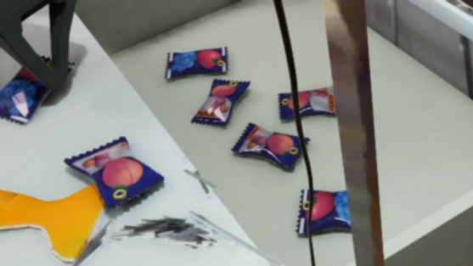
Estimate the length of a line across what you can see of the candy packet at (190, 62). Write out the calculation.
Actual size ≈ 5.9 cm
Edge pixels: (166, 65), (228, 59)
Apparent size = √((228 − 166)² + (65 − 59)²) = 62 px
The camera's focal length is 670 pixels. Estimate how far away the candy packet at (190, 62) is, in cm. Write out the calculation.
Depth = focal length × actual size / apparent size = 670 × 5.9 / 62 = 63.8 cm
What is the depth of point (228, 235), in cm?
36.6
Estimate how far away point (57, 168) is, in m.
0.42
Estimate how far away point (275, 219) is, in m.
0.50
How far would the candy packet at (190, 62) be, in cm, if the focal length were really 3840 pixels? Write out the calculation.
Depth = focal length × actual size / apparent size = 3840 × 5.9 / 62 = 365.4 cm
